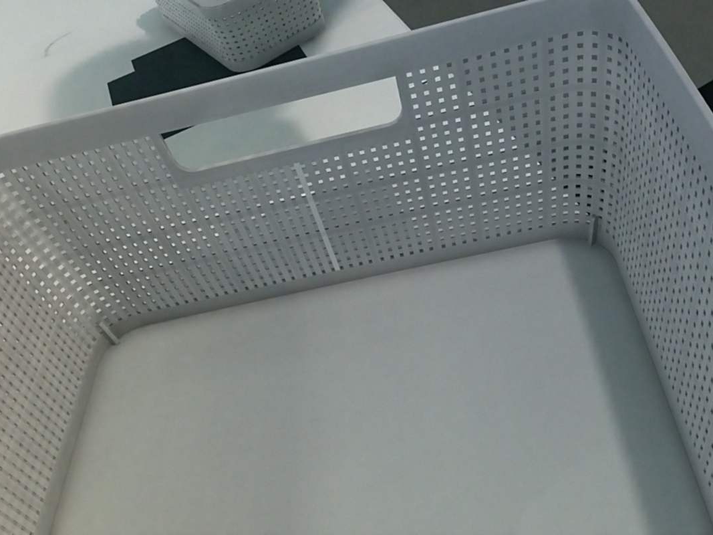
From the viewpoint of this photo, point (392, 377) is 13.6 inches away.
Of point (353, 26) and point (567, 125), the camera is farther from point (567, 125).
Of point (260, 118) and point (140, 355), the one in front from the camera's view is point (140, 355).
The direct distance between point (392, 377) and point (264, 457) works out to 2.6 inches.
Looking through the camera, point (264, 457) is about 13.2 inches away.
